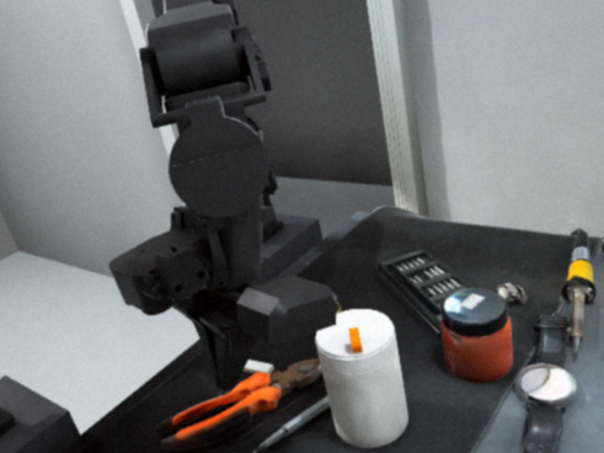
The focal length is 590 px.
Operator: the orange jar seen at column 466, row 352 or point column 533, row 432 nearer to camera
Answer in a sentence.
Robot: Point column 533, row 432 is closer to the camera.
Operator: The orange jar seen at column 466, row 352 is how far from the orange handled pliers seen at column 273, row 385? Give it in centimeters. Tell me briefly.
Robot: Estimated: 18.2 centimetres.
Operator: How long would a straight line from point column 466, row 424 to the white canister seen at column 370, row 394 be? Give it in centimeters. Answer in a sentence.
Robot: That's roughly 9.4 centimetres.
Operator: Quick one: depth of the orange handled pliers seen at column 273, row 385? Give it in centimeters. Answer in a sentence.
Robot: That's 56.3 centimetres.
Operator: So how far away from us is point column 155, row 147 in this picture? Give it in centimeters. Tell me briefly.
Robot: Roughly 209.5 centimetres.
